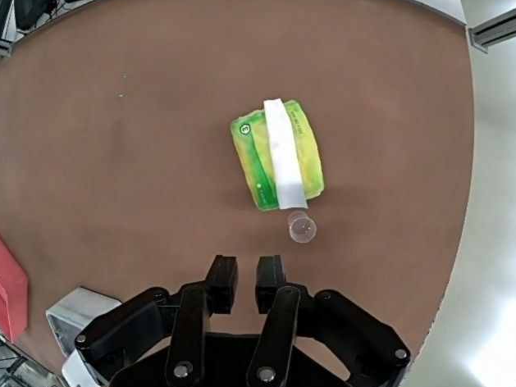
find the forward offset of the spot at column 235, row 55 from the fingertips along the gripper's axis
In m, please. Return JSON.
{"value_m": 0.200}
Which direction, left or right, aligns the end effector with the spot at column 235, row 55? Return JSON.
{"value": "left"}
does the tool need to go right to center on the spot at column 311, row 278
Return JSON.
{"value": true}
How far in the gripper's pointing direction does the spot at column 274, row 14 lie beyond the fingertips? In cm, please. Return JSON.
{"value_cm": 19.8}
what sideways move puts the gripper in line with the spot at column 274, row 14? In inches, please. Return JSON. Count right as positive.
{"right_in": 0.9}
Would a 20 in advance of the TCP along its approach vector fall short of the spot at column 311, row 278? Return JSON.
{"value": false}
